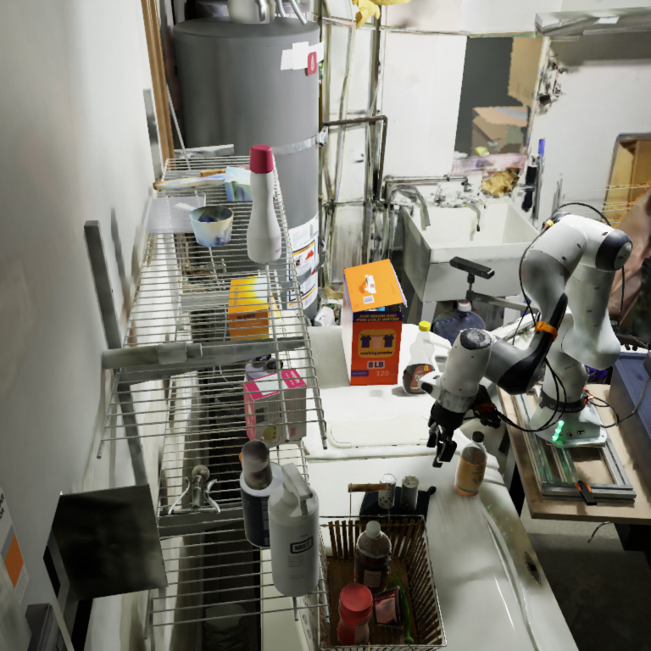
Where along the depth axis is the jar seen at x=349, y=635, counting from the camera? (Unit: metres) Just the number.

1.31

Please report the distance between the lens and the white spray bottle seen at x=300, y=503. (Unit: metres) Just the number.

0.96

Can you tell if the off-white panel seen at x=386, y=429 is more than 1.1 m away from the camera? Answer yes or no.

yes

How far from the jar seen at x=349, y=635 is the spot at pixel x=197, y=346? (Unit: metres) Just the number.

0.71

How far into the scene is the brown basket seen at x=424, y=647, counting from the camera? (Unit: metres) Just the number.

1.26

